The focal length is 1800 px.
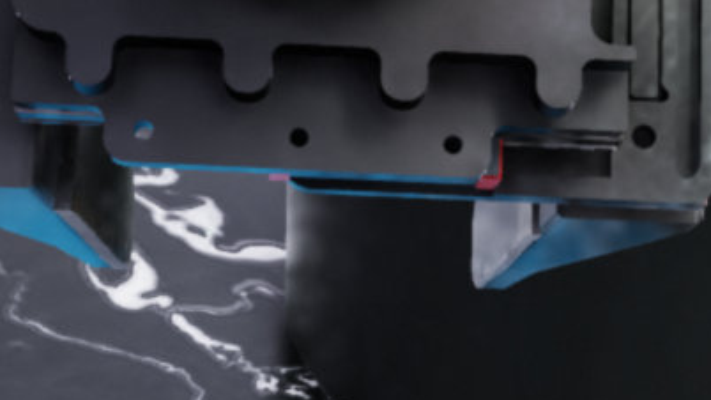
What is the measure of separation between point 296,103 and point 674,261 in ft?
0.68

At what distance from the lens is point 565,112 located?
0.23m

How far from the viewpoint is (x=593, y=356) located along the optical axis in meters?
0.44

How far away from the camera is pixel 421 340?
0.46 metres

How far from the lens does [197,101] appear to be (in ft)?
0.77

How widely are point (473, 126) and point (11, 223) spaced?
0.270 feet

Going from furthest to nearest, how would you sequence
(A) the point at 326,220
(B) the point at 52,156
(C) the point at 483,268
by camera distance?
(A) the point at 326,220 → (C) the point at 483,268 → (B) the point at 52,156

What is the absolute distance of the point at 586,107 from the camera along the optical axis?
23.5 centimetres

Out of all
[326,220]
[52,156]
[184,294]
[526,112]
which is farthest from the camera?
[184,294]

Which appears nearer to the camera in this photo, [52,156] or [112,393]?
[52,156]

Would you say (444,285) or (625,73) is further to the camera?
(444,285)

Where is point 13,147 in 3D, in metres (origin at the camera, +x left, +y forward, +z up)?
(0.047, 0.250, 0.007)

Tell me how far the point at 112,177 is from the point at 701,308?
0.18 metres

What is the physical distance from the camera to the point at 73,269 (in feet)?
1.81

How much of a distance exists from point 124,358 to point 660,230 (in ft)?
0.93

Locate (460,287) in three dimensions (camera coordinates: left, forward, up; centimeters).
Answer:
(-2.6, 44.5, -2.2)

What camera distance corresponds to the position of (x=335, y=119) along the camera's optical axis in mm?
234

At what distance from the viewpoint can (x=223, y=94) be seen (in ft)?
0.77

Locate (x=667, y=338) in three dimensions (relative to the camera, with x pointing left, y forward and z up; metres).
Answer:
(-0.076, 0.434, -0.034)

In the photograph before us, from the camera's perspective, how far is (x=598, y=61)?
0.759ft

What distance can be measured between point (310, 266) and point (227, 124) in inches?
10.39

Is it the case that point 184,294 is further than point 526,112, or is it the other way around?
point 184,294

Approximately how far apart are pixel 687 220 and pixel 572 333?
190mm
